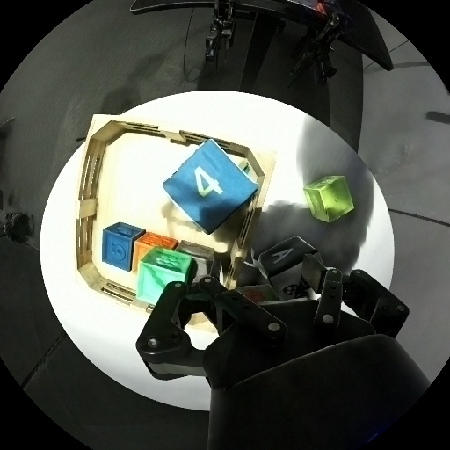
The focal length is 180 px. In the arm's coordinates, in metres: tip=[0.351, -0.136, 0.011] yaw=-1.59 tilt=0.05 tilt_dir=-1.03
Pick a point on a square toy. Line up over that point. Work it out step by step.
Square toy: at (213, 177)
Going straight down, the gripper lands at: (250, 239)
Gap right in the picture ≈ -0.045 m
Gap up in the picture ≈ 0.079 m
Picture right, in the arm's axes = (cos(yaw), sin(yaw)) = (cos(-1.59), sin(-1.59)) = (-0.019, -1.000)
Picture up, in the arm's axes = (-sin(yaw), cos(yaw)) = (1.000, -0.019)
Move = gap right × picture right + gap up × picture up = -0.045 × (-0.019, -1.000) + 0.079 × (1.000, -0.019) = (0.080, 0.043) m
New position = tip + move = (0.351, -0.136) + (0.080, 0.043) = (0.431, -0.093) m
Distance to move = √(0.080² + 0.043²) = 0.091 m
Lined up already (within 0.02 m)? 0.091 ≥ 0.02, so no
